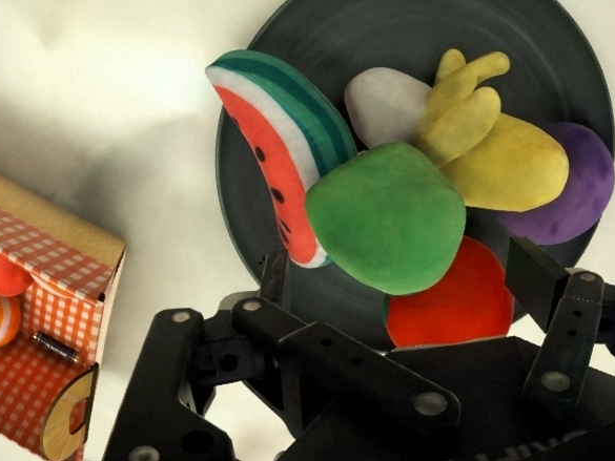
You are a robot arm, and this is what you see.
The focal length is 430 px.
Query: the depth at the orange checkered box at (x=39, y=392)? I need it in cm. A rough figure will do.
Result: about 28 cm
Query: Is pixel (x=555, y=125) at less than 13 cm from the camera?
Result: nope
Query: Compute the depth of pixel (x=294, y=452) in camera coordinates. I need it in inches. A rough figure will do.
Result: about 3 in
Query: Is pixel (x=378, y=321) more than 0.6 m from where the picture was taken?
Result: nope
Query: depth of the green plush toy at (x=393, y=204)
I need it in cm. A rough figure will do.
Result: about 16 cm
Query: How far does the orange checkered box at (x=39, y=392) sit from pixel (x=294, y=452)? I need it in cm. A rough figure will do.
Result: about 31 cm
